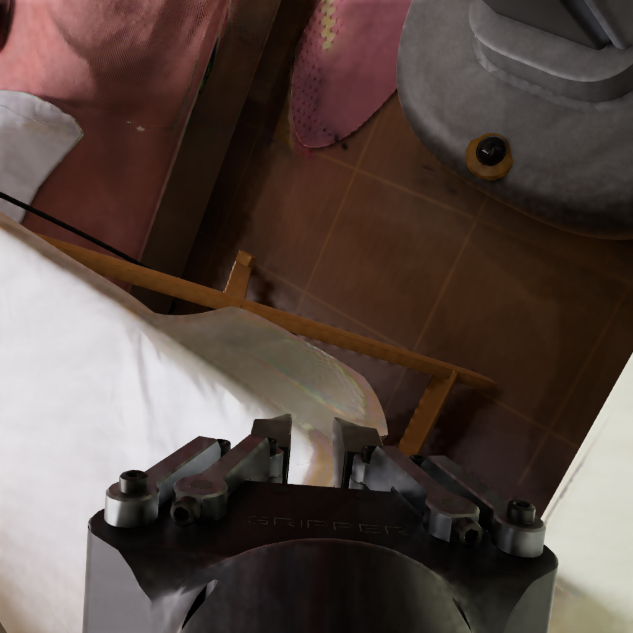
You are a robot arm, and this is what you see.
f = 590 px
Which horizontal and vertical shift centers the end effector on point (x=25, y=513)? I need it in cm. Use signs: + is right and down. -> (-26.2, 17.6)
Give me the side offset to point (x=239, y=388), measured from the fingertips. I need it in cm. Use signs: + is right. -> -4.9
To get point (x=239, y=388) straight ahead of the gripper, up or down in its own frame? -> down
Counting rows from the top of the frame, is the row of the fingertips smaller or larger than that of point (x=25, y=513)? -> smaller
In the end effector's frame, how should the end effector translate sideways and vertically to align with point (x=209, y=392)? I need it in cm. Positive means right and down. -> (-7.2, 3.7)
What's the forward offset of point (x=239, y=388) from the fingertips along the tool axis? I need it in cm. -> 19.3
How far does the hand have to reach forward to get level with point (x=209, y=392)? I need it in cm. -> 20.0
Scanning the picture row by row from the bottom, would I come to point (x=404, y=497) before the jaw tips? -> yes
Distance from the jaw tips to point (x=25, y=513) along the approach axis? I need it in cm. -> 30.4
